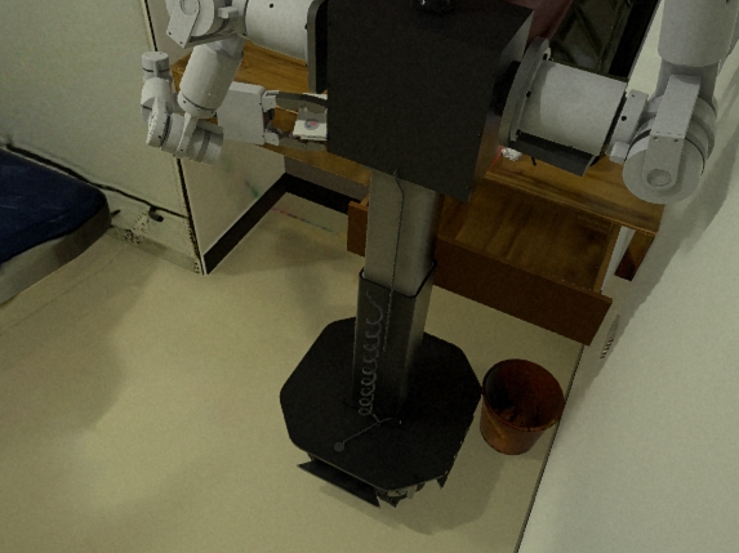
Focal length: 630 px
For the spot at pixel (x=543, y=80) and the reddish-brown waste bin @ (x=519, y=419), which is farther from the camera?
It's the reddish-brown waste bin @ (x=519, y=419).
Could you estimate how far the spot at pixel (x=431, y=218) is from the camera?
About 1.25 m.
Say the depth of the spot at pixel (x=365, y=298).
Looks like 1.43 m.
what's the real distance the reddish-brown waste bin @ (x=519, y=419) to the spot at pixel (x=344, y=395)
Around 0.64 m.
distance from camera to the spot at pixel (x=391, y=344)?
Approximately 1.51 m.
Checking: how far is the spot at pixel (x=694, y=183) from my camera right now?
Somewhere near 0.88 m.
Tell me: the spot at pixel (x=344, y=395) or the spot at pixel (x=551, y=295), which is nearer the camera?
The spot at pixel (x=551, y=295) sits closer.
